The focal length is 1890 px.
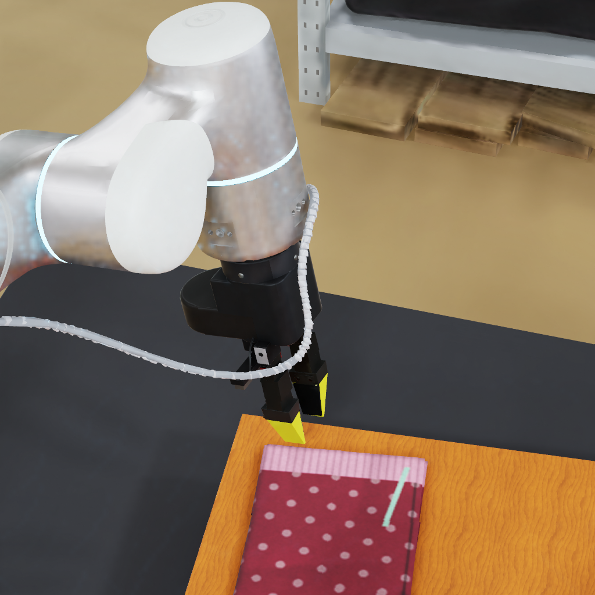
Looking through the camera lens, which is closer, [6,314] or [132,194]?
[132,194]

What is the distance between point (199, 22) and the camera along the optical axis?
1.44m

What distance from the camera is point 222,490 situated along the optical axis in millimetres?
1696

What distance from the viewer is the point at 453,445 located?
5.689 feet

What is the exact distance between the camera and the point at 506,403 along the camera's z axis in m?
1.88

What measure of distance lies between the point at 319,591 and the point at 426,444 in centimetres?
20.7

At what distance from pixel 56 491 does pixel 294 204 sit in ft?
1.50

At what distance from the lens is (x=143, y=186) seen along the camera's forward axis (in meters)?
1.38

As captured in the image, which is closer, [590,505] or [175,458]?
[590,505]

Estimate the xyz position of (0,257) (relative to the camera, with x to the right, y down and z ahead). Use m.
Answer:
(-0.214, -0.029, 1.364)

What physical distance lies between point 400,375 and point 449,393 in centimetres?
5.5

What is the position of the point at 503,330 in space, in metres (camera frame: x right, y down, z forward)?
(0.214, 0.035, 1.965)

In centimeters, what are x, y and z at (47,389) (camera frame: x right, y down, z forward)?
(-25.3, 9.3, 190.8)

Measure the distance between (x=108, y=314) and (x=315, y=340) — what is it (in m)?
0.42

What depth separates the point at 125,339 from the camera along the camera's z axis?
6.439 feet

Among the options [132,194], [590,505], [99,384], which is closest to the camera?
[132,194]

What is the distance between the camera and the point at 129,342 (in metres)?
1.96

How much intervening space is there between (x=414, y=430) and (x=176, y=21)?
0.57 m

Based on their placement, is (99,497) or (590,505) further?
(99,497)

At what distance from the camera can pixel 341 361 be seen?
6.339 feet

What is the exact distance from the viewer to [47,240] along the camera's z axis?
1.43 metres

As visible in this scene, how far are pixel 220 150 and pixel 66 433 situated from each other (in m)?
0.52

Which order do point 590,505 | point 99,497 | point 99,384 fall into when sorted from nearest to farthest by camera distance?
point 590,505, point 99,497, point 99,384
